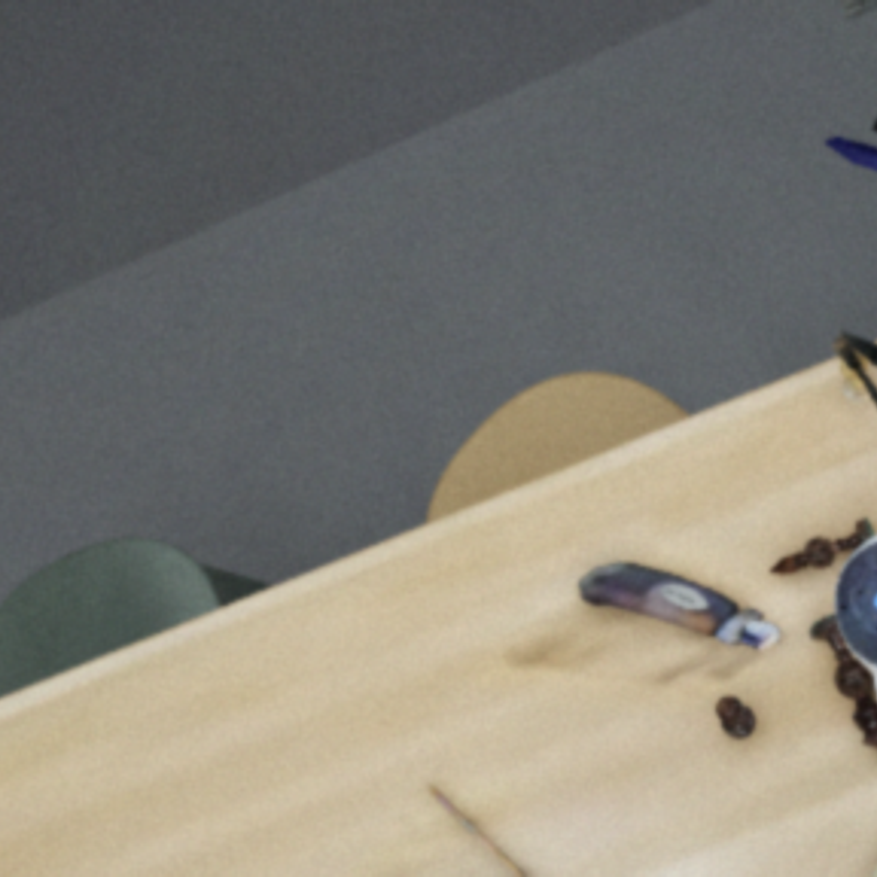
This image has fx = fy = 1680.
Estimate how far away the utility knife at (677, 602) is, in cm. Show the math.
Real size ≈ 17.0 cm
Endpoints: (586, 575), (778, 632)
Apparent size = √((778 - 586)² + (632 - 575)²) = 200 px
Distance from the camera = focal length × real size / apparent size = 1680 × 17.0 / 200 = 142.8 cm
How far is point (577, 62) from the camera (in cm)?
285.1
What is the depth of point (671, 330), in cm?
263.3
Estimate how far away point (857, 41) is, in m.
2.74
